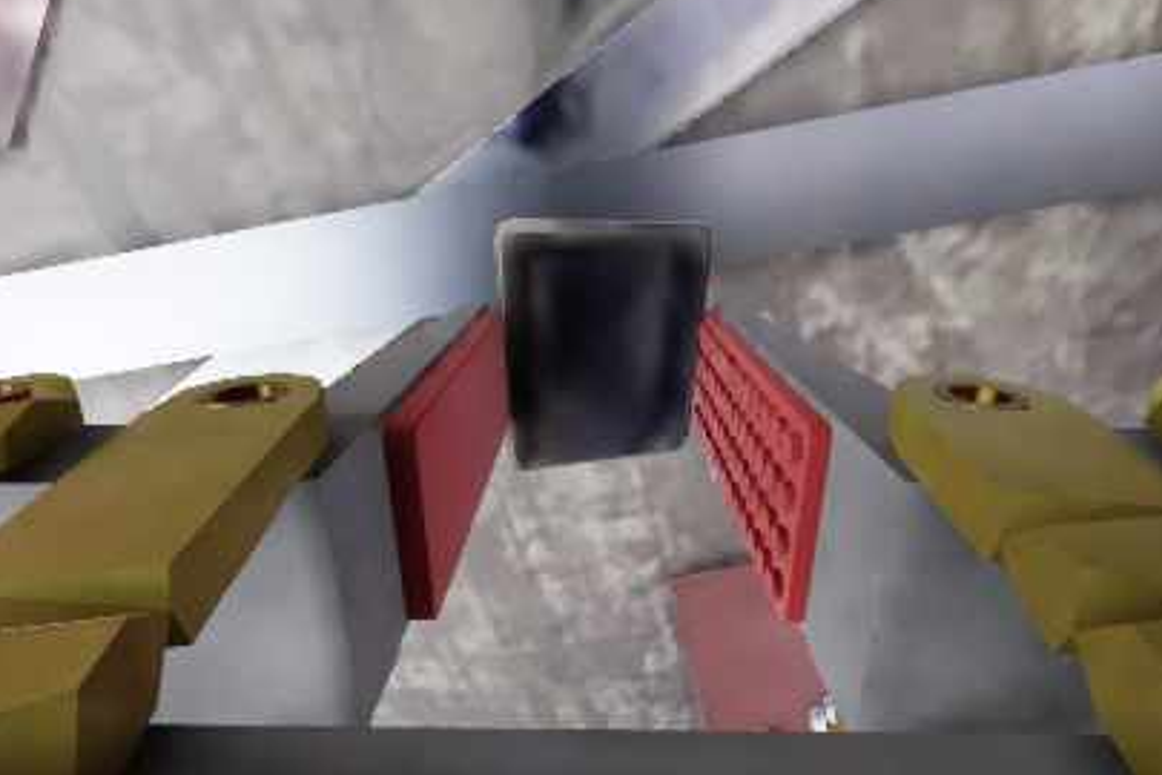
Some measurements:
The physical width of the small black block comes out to 3 cm.
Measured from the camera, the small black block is 10 cm away.
